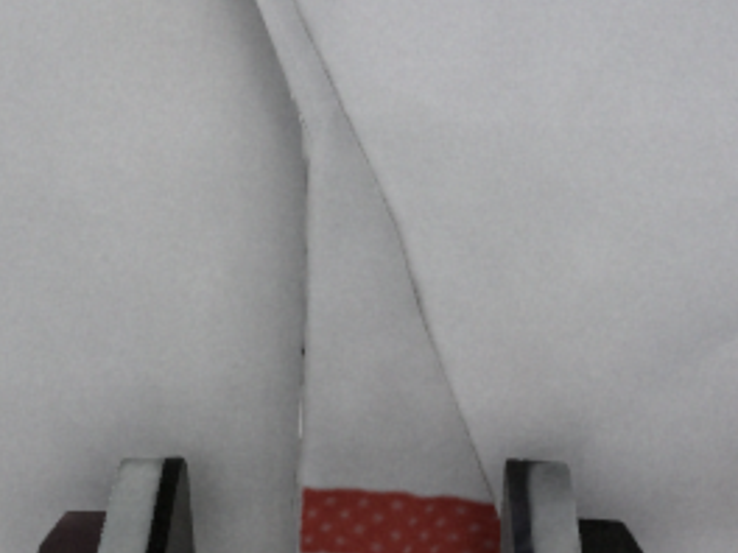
camera to the spot at (501,456) distance pls
Round it. Spell it out. Answer: Fifteen centimetres
camera to the spot at (306,495) distance pls
Round it. Spell it out. Answer: Sixteen centimetres
camera to the spot at (719,286) distance pls
Round it. Spell it out. Answer: Fourteen centimetres
